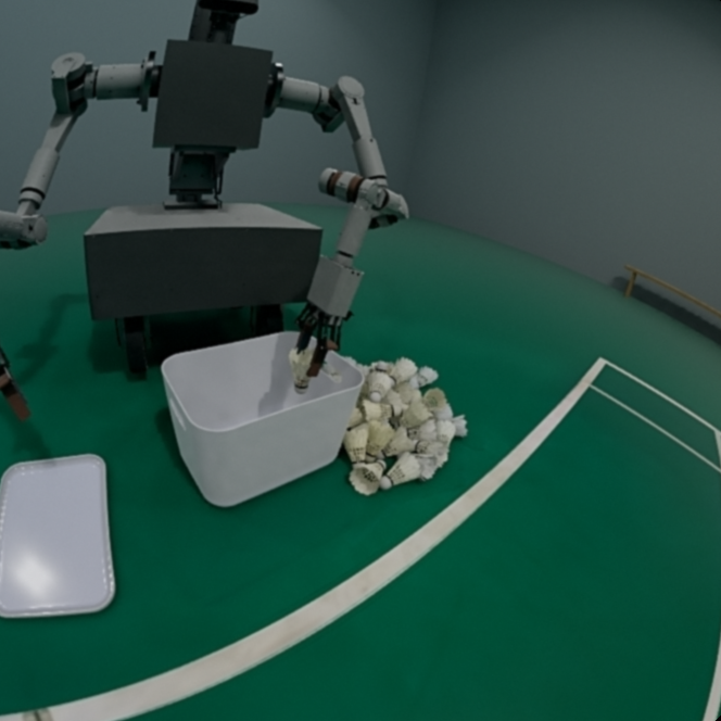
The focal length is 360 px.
What depth does the camera see the spot at pixel column 561, row 655 at? Roughly is fine. about 38 cm
Depth comparison between the white plastic bin located at column 231, row 448 and the cream shuttlecock located at column 378, row 431: which is farther? the cream shuttlecock
What is the true 3D distance from the white plastic bin located at column 231, row 448 to the spot at pixel column 459, row 357? Roughly is fine. about 98 cm
How far is the white bin lid located at column 64, row 535 from me, looking through this camera? Roughly is fine. about 40 cm
Range to the spot at pixel column 673, row 402? Roughly is fine. about 132 cm
Tell me the distance from the viewpoint to the spot at pixel column 165, row 237. Roughly is fine. about 64 cm
